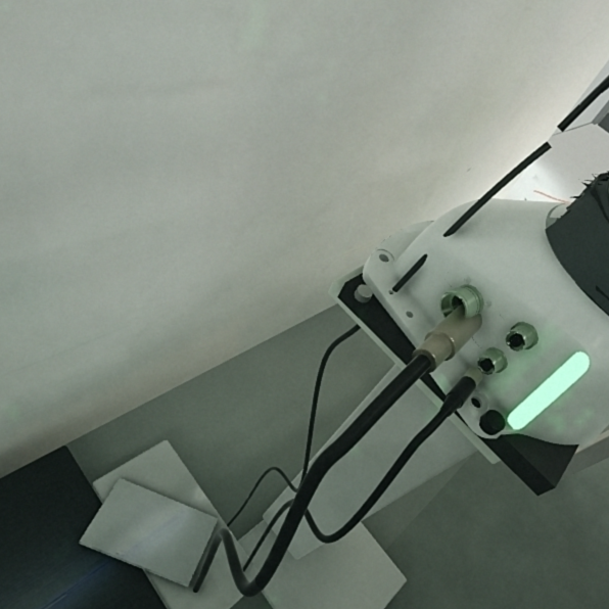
pixel (235,471) distance to camera ... 87.8 cm.
distance pixel (565,442) to pixel (533,583) ... 82.3 cm.
pixel (594,443) depth estimate ... 95.5 cm.
range to pixel (444,456) ... 39.1 cm.
pixel (64,489) depth (from camera) ... 69.9 cm.
pixel (235,471) to pixel (64,489) dist ... 29.5 cm.
